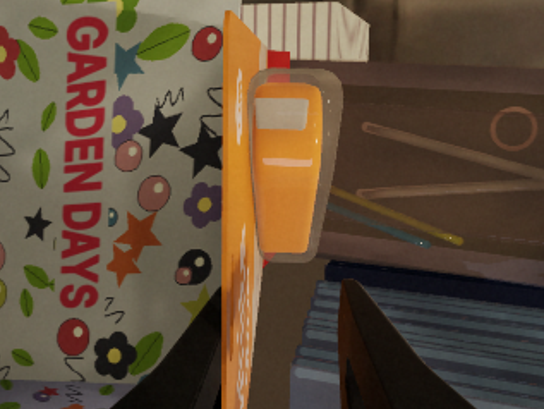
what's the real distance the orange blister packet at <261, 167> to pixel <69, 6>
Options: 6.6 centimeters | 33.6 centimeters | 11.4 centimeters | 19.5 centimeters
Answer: 6.6 centimeters
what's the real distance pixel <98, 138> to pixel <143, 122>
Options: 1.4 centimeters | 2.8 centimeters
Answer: 1.4 centimeters
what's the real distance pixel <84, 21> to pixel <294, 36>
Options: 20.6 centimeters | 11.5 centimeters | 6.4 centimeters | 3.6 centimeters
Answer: 20.6 centimeters
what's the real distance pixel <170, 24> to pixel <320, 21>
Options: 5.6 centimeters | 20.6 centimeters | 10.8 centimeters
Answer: 20.6 centimeters
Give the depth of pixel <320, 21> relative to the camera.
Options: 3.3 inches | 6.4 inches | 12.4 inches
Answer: 12.4 inches
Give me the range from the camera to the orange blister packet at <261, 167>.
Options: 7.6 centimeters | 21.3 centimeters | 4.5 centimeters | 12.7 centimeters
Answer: 12.7 centimeters
